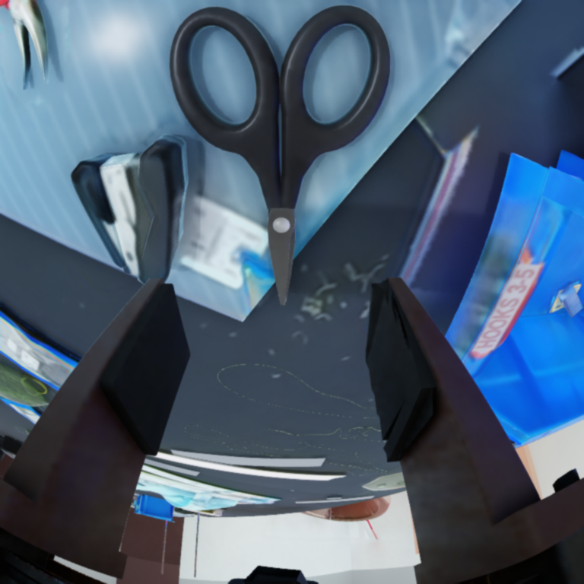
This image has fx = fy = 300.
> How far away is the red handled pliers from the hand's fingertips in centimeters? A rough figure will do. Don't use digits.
twelve centimetres
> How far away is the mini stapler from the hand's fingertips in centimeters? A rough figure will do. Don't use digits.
seven centimetres
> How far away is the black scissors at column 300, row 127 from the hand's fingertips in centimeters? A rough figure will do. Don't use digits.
six centimetres
